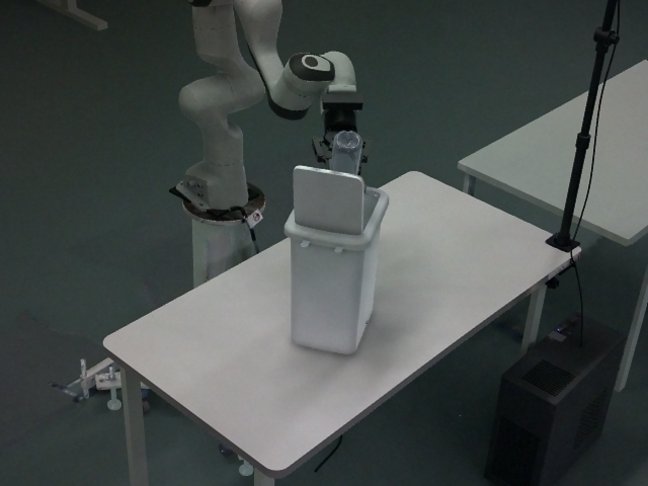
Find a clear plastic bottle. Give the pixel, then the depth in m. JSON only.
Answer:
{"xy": [342, 157], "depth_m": 2.217}

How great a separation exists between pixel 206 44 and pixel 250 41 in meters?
0.249

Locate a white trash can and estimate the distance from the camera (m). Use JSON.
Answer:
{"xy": [339, 294], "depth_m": 2.336}

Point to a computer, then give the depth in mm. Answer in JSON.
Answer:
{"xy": [552, 387], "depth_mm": 2875}

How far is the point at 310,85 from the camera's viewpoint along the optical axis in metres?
2.380

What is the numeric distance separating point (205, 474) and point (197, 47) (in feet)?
4.186

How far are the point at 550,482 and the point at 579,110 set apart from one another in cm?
129.9

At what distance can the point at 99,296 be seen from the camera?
3828mm

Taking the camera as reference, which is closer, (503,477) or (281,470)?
(281,470)

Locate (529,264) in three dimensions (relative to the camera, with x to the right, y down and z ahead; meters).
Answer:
(0.554, 0.059, 2.788)

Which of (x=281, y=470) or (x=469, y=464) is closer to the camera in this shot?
(x=281, y=470)

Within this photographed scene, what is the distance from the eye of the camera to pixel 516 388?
2.887 metres

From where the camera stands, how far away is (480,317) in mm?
2585

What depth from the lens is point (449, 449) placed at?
10.648 ft

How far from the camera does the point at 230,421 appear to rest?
2.240 metres

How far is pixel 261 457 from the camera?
7.074 feet

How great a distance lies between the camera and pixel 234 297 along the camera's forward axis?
2.613 meters

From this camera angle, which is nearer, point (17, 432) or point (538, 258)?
point (538, 258)

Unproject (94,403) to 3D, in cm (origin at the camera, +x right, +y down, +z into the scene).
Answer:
(-74.5, 52.1, 335.1)

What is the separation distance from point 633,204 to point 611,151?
326 mm
